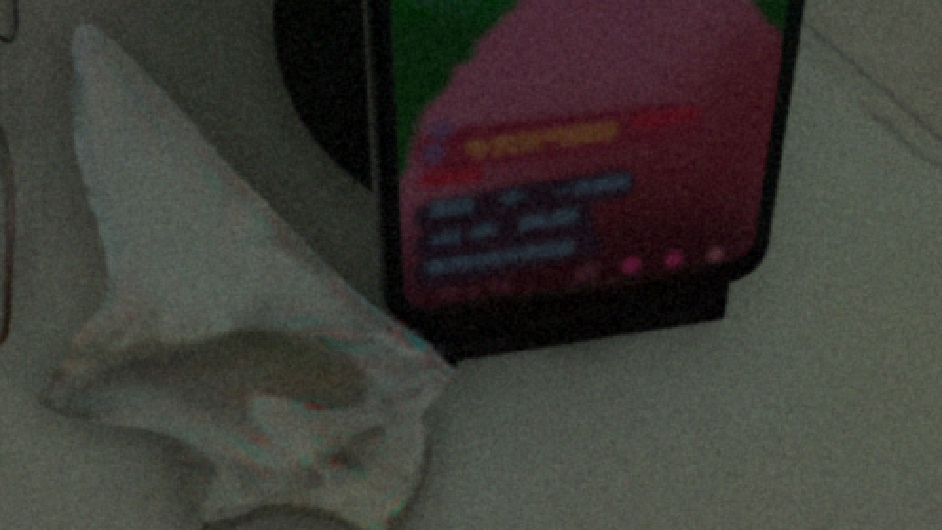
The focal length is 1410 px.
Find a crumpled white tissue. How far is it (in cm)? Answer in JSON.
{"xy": [181, 331], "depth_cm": 27.7}
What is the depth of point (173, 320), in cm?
27.6
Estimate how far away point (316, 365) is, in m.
0.278
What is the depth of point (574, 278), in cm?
27.8
